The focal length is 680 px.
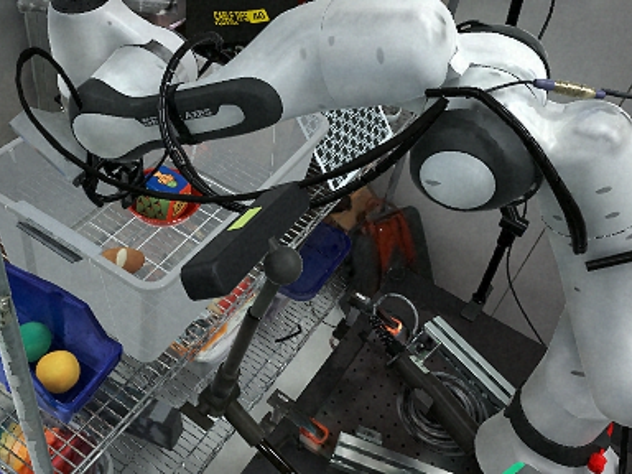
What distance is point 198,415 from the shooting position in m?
0.725

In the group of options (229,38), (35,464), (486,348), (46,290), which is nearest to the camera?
(35,464)

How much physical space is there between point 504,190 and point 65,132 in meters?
0.557

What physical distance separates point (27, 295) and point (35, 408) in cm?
33.0

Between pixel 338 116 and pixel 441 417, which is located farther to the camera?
pixel 338 116

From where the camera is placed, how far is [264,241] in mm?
559

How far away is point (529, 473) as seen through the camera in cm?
95.0

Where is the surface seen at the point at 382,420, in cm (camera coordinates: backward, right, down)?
(-110.4, 10.7, 29.6)

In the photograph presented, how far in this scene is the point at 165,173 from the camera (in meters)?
1.343

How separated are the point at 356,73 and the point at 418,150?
0.308 feet

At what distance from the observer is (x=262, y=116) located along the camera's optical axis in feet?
2.206

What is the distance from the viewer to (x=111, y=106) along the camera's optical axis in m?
0.708

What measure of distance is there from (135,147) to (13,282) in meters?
0.487

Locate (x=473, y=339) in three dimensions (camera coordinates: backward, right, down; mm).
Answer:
(-1267, 288, 189)

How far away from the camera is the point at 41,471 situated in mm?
915

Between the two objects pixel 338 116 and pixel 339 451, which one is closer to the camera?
pixel 339 451

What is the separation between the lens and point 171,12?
6.007 ft
